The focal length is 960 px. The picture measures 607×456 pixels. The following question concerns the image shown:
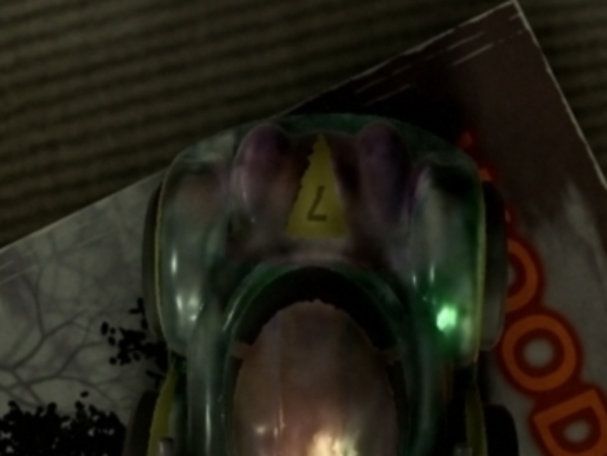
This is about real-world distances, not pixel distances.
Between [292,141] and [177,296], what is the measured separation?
0.103ft

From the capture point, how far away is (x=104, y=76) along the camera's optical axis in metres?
0.212

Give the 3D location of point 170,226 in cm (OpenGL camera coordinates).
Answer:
(-2.1, 0.0, -15.0)

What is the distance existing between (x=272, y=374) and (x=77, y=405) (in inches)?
2.61

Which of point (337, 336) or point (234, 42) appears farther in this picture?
point (234, 42)

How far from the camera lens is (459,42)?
0.181 meters

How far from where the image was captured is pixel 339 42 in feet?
0.688

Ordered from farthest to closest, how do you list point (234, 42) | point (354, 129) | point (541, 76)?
point (234, 42) → point (541, 76) → point (354, 129)

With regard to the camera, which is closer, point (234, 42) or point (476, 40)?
point (476, 40)

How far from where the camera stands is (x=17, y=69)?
0.217 metres

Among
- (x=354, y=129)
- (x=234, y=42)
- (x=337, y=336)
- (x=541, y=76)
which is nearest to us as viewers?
(x=337, y=336)

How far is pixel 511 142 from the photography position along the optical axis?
0.181 meters

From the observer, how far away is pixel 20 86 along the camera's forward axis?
21.7cm

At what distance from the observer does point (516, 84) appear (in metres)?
0.181

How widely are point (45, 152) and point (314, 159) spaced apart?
89 mm

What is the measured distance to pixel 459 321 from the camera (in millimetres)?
149

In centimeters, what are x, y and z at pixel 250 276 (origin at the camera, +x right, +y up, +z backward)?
(-0.8, -0.7, -14.6)

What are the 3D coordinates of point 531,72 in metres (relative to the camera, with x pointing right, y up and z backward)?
(0.043, 0.029, -0.180)

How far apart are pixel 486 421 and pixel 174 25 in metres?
0.108

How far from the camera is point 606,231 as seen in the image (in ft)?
0.590

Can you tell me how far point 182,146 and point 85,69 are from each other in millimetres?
29

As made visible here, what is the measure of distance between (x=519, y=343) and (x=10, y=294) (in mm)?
98

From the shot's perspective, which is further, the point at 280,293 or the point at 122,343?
the point at 122,343
